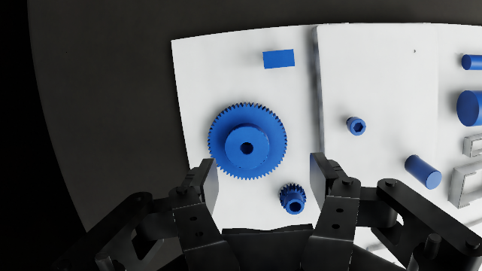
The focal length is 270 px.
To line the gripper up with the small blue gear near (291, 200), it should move 0.9 in to the right and 1.8 in down.
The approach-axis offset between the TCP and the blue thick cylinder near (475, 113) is 1.4 in.
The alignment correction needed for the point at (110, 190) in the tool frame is 5.9 in to the left and 2.4 in down.
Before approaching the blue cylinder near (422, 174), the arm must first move 4.9 in to the right and 0.7 in down.
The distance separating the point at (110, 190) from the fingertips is 7.0 in.
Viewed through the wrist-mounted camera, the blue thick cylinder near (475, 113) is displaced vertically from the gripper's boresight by 1.0 in up.
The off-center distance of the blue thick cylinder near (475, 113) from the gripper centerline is 7.3 in to the right.
